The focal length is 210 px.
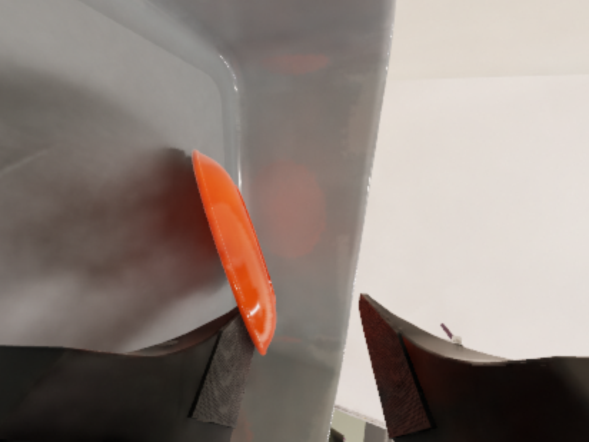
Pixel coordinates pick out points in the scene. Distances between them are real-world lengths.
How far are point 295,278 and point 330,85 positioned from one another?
21.2 centimetres

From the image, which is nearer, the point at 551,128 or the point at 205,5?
the point at 205,5

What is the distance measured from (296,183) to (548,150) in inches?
22.52

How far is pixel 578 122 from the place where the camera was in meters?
0.424

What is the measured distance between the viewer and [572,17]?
0.933ft

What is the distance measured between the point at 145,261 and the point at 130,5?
158 millimetres

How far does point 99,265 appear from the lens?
0.425ft

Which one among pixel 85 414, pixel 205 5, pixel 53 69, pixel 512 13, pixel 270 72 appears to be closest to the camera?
pixel 85 414

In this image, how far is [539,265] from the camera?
0.479 m

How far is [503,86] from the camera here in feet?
1.494

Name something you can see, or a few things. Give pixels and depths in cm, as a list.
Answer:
- orange plate (239,271): 9.8 cm

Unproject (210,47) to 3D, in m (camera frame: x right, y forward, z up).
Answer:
(-0.070, 0.196, 0.145)

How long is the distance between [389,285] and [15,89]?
27.36 inches

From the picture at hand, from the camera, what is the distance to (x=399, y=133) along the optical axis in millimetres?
535

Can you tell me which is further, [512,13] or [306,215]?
[512,13]

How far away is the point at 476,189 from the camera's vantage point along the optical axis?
0.498 metres

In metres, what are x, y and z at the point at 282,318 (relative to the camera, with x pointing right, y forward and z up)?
(-0.015, 0.284, -0.137)

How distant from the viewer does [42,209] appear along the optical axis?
0.348 feet
